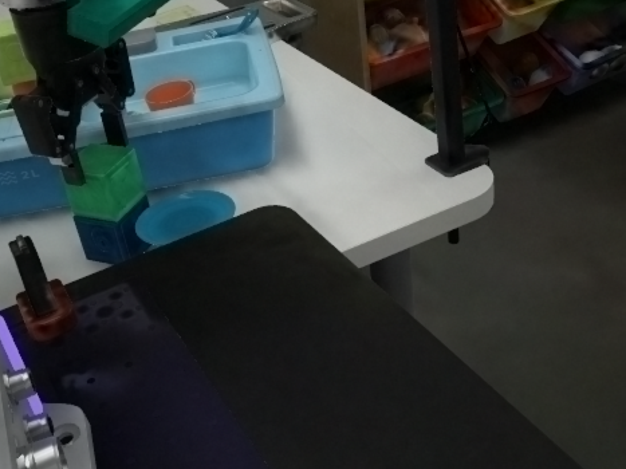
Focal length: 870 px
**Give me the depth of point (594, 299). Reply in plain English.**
It's about 5.7 ft away.

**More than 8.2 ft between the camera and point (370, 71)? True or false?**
false

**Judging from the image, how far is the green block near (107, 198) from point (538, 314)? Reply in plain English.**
My estimate is 3.7 ft.

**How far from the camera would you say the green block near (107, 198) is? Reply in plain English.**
Depth: 2.6 ft.

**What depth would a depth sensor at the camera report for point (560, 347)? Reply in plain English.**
Point (560, 347) sits about 5.4 ft away.

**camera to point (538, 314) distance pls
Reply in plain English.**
5.6 ft or so.

